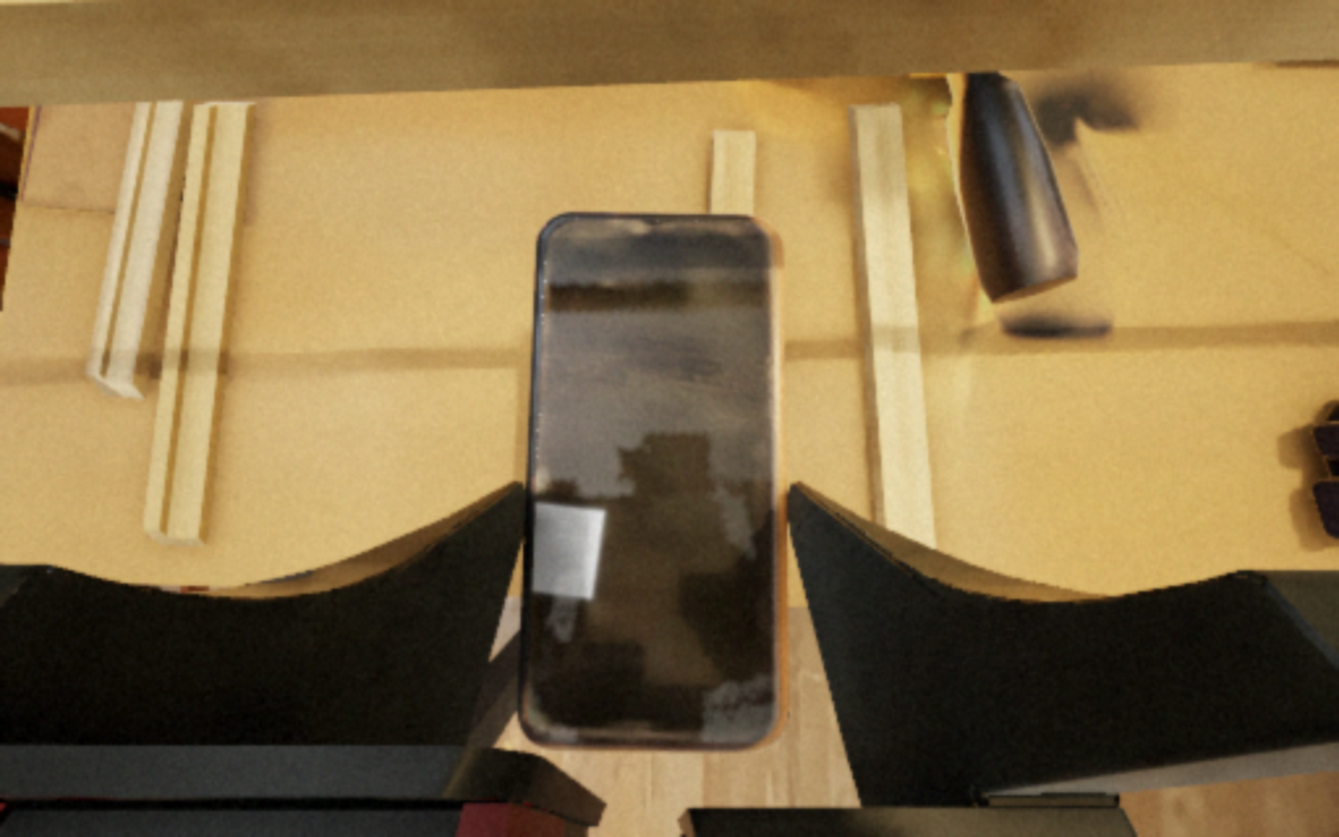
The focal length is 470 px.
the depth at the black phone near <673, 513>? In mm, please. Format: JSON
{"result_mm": 147}
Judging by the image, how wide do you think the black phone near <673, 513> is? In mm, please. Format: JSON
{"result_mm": 81}
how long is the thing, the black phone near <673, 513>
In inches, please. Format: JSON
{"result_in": 6.6}
